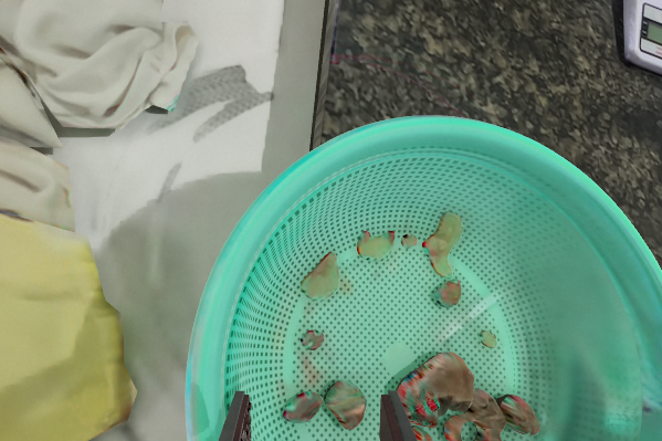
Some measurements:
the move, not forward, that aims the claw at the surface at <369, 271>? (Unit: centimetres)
4.3 right; 0.4 up

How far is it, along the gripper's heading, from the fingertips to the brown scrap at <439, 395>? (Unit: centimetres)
11.8

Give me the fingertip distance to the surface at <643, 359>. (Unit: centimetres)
24.0

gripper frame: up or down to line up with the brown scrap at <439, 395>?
down

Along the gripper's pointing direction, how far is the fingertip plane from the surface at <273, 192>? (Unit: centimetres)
7.1

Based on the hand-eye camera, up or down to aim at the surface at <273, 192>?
up

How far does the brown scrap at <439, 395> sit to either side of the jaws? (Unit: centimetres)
8.7 right

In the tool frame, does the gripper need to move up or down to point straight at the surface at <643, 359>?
down

